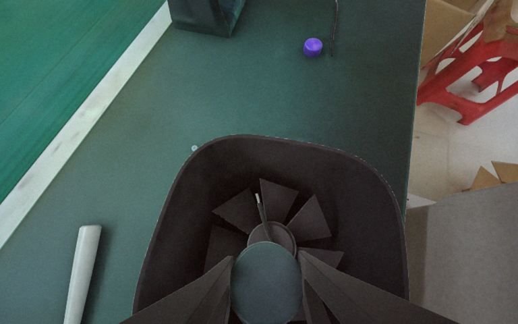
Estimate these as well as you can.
Q: Estimate how far the purple round knob sits to the left or right of the gripper tips. (in m) Answer in a sentence.
A: Compared with the fingertips, the purple round knob sits off to the side by 0.074 m right.
Q: In the approach direction, what's the distance between the fingertips and the purple round knob in m? Answer in a sentence.
A: To be level with the purple round knob, the gripper must still advance 0.205 m.
Q: Compute the up-down displacement of the purple round knob from the gripper's pointing axis in the tool frame. (in m) Answer in a sentence.
A: The up/down offset of the purple round knob from the tool axis, in the gripper's own frame, is 0.202 m up.
